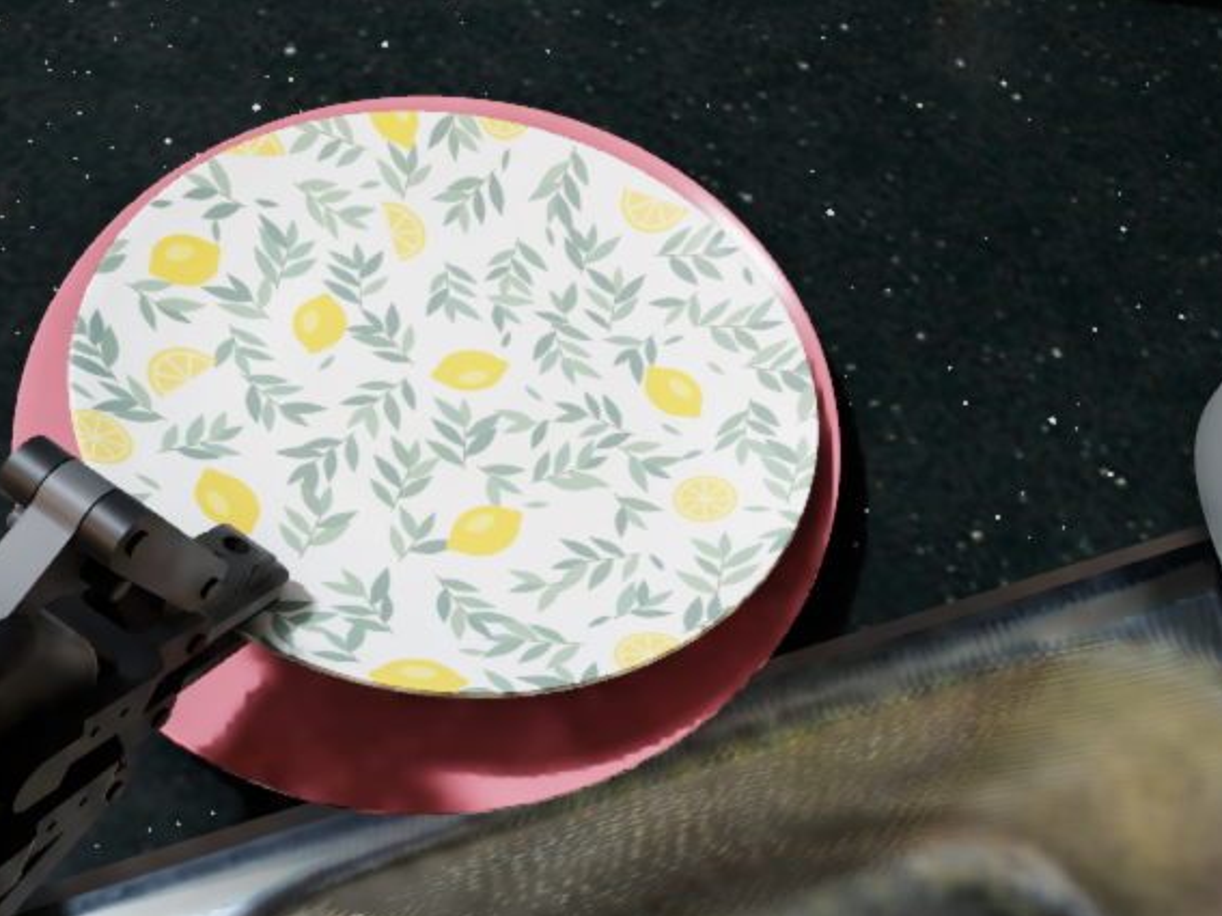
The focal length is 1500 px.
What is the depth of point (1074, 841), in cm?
58.3
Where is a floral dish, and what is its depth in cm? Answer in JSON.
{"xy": [544, 317], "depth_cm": 43.7}
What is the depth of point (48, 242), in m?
0.45
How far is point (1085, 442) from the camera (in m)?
0.46
